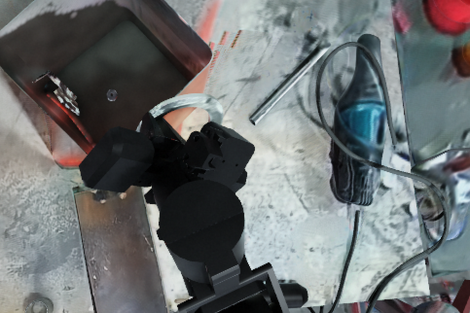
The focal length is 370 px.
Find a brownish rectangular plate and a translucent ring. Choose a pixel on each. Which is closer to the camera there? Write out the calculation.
Brownish rectangular plate: at (111, 262), depth ≈ 65.5 cm
Translucent ring: at (192, 99), depth ≈ 42.3 cm
Comparison: 42.3 < 65.5
Answer: translucent ring
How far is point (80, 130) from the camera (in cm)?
71.2
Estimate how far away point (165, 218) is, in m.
0.242
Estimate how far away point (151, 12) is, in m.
0.628
